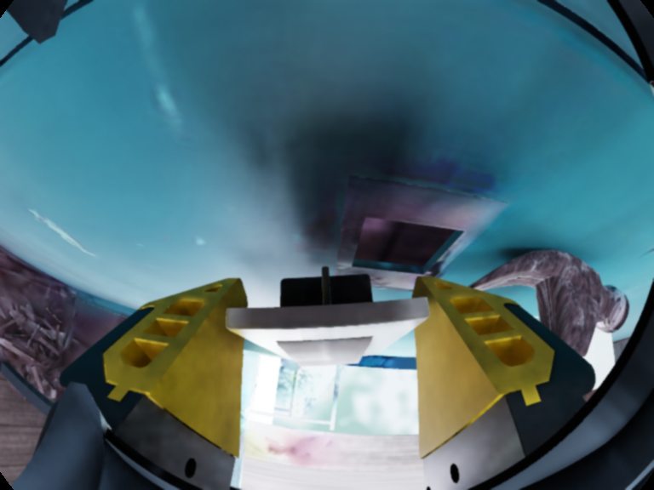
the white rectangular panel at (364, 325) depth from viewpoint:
0.073 meters
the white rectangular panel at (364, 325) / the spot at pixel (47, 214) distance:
0.275 meters
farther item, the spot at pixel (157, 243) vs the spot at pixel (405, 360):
the spot at pixel (405, 360)
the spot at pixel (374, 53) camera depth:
0.049 meters
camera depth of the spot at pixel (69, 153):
0.083 meters
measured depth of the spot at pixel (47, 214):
0.151 meters
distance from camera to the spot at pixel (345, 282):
0.109 meters
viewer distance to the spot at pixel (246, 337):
0.085 meters
